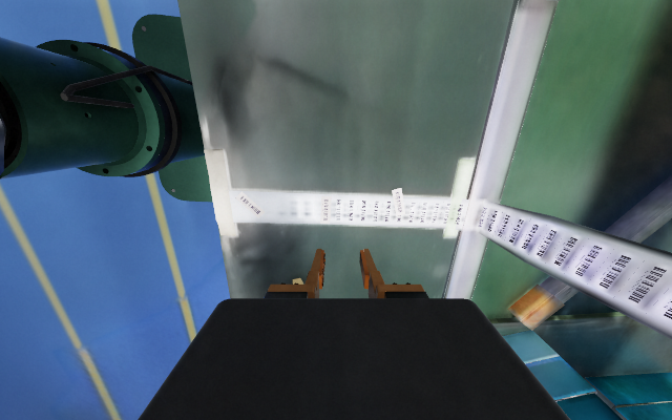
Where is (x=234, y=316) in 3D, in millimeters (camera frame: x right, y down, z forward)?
(-47, 50, 103)

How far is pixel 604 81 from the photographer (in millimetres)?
229

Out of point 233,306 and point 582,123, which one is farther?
point 582,123

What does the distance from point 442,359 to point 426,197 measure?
19.8cm

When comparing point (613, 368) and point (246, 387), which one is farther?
point (613, 368)

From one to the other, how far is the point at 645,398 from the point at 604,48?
0.531 metres

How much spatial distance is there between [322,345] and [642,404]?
1.977 feet

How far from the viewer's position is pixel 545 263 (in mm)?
190

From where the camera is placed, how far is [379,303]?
0.110 meters

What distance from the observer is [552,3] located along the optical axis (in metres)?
0.196

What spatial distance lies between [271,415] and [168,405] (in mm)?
33

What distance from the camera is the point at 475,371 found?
0.261ft

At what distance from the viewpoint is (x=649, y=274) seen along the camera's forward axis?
0.136 metres

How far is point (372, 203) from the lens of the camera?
0.254 metres

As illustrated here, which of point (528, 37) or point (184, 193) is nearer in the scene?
point (528, 37)

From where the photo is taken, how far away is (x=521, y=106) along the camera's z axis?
0.735 ft

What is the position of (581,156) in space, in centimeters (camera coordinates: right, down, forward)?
(28.7, -6.2, 25.6)
